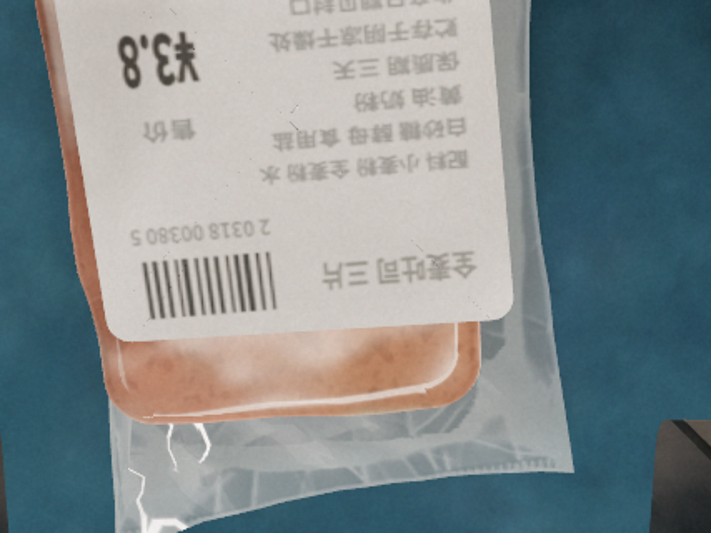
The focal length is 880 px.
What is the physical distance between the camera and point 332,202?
0.478 ft

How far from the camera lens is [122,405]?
0.502ft

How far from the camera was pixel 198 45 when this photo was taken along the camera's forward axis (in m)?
0.14

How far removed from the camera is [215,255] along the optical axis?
147 millimetres

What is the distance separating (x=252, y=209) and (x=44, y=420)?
0.284 feet

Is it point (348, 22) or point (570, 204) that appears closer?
point (348, 22)

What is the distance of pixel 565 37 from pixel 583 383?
76mm

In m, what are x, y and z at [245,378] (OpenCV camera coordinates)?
(-0.019, 0.019, 0.152)

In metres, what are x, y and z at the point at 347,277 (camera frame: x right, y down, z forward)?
(-0.001, 0.002, 0.148)

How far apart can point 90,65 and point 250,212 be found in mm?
34

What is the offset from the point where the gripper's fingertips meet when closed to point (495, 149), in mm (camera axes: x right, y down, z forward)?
(26, -47, 23)

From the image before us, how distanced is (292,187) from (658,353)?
3.90 inches

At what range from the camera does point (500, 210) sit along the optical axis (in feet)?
0.48

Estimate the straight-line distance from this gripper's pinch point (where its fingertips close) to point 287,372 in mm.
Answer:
33

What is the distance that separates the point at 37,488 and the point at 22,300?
4.4 cm

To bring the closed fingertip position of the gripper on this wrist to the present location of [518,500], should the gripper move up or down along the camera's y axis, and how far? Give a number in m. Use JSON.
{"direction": "down", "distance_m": 0.026}

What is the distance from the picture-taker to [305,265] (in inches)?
5.82

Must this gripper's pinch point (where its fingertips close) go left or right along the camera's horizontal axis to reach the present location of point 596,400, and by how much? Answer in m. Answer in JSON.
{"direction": "right", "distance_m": 0.058}

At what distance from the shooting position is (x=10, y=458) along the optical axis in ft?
0.66

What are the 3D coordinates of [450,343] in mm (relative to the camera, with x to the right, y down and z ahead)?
(16, 13, 152)

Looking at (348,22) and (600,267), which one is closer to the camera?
(348,22)

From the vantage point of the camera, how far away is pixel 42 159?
0.19 meters

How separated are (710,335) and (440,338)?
7.8cm

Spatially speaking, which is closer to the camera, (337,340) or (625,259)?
(337,340)

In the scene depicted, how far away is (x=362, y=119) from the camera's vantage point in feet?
0.47
